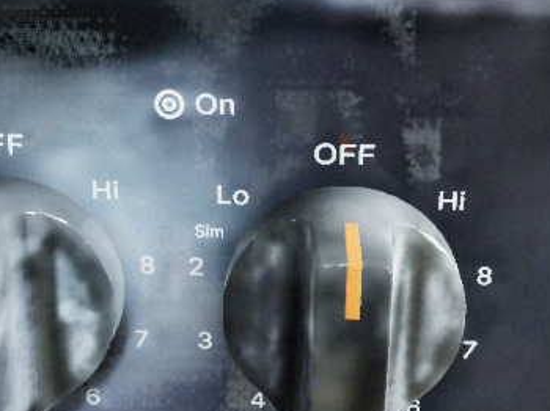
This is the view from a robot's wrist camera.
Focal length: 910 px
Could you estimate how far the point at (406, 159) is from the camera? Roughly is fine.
19 cm
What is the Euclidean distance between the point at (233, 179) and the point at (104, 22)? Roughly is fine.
4 cm
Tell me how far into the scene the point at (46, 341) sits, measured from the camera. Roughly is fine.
19 cm
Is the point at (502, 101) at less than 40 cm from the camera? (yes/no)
yes
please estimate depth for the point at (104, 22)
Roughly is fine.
18 cm
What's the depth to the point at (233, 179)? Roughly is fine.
19 cm
